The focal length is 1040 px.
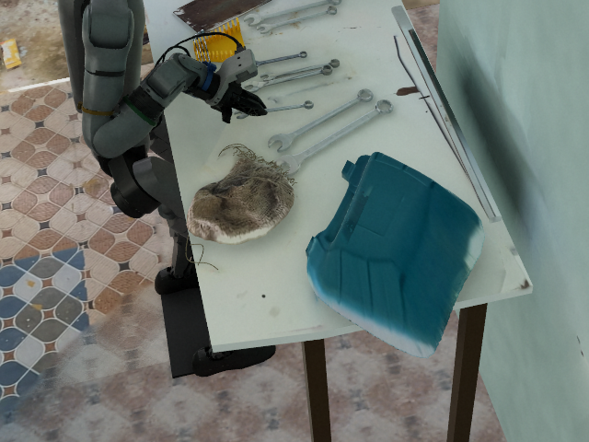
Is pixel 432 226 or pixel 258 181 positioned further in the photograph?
pixel 258 181

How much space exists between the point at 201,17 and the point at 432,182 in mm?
691

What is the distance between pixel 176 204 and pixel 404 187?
1.738 feet

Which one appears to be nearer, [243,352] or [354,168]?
[354,168]

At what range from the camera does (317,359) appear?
181.7cm

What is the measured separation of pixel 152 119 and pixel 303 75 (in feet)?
1.17

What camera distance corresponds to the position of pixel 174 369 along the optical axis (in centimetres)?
248.9

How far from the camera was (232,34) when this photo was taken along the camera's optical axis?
6.811 feet

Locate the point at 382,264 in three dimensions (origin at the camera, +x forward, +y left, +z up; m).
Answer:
(1.585, -0.134, -0.066)

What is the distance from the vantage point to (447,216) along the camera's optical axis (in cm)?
165.6

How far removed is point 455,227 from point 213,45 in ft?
2.23

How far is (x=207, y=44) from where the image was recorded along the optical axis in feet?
6.75

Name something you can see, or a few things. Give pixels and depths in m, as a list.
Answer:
- wrench [267,27]: 2.079 m
- brown burlap rag [248,181]: 1.787 m
- teal plastic tool case [383,250]: 1.595 m

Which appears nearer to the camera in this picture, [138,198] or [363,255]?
[363,255]

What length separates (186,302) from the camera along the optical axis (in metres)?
2.62

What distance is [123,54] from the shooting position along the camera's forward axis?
5.546 feet

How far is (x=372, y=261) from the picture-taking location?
1.59 metres

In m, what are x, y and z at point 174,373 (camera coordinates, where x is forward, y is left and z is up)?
(2.482, 0.286, -0.362)
